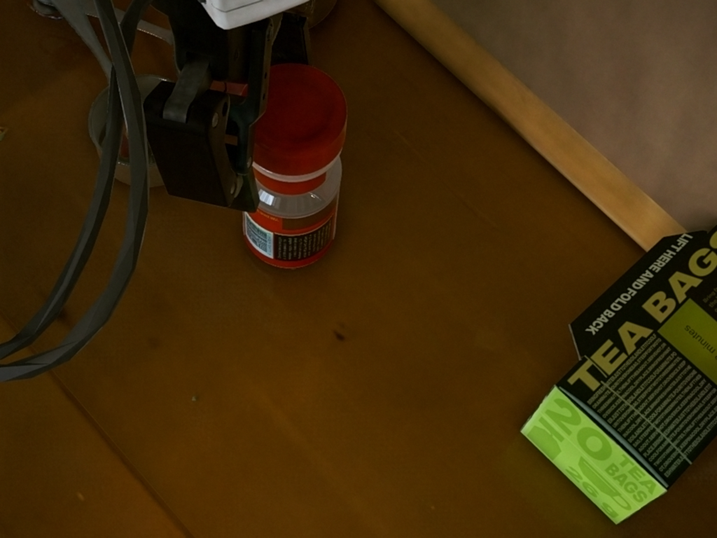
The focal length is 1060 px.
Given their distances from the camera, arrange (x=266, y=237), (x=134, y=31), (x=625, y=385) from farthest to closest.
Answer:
(x=266, y=237), (x=625, y=385), (x=134, y=31)

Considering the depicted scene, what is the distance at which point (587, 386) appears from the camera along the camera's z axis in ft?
1.667

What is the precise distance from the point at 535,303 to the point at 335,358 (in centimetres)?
12.1

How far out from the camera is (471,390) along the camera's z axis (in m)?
0.587

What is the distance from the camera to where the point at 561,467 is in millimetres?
568

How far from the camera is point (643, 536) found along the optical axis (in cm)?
56.0

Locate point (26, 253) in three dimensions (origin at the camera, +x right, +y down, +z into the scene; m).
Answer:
(-0.188, -0.009, 0.601)

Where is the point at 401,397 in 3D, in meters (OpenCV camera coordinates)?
(0.024, 0.070, 0.582)

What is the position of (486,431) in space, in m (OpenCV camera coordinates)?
(0.070, 0.088, 0.578)

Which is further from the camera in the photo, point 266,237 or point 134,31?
point 266,237

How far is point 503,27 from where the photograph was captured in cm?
60.1

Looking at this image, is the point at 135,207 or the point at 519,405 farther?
the point at 519,405

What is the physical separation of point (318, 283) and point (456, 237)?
8.7 cm

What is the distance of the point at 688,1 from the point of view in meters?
0.490

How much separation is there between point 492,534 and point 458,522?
0.062ft

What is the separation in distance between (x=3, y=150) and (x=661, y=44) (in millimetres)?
376

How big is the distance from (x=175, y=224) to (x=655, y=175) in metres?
0.271

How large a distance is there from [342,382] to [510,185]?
16.3 cm

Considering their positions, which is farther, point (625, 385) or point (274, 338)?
point (274, 338)

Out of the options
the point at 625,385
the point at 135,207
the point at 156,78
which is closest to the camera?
the point at 135,207

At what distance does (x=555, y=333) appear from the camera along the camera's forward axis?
605 mm

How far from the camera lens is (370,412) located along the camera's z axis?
1.894 ft

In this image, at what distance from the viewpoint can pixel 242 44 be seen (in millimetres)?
414
